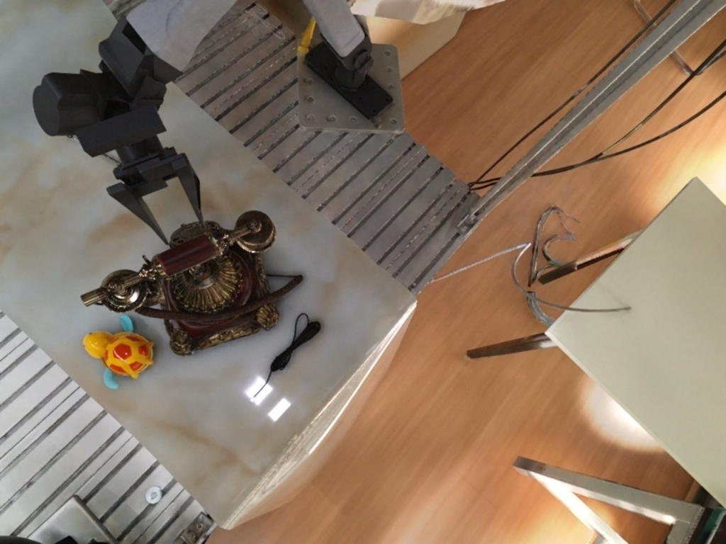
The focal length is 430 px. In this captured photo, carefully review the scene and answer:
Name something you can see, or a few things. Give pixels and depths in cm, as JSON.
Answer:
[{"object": "toy turtle", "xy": [135, 352], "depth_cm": 69.3}, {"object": "bundled black cable", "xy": [312, 330], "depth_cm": 77.9}]

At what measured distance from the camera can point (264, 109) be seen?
904 mm

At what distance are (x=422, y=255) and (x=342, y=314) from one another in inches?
8.07

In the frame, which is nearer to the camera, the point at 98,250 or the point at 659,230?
the point at 98,250

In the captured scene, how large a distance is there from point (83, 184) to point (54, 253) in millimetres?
138

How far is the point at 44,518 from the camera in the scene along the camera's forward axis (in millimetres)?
658

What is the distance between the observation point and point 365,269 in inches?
33.37

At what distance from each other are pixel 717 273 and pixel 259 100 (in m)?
1.11

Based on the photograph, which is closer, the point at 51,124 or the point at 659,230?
the point at 51,124

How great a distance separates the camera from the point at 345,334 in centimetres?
80.5

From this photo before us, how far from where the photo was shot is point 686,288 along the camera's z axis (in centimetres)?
98.5

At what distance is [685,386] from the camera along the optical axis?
919mm

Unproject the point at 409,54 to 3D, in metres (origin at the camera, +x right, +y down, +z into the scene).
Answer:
(0.185, -0.866, 1.734)

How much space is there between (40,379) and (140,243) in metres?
0.27

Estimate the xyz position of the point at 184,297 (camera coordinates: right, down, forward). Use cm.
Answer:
(-27.4, 4.0, 66.8)

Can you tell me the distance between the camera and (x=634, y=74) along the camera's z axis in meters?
0.48

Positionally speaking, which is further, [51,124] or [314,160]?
[314,160]

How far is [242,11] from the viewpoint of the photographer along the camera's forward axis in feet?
3.16
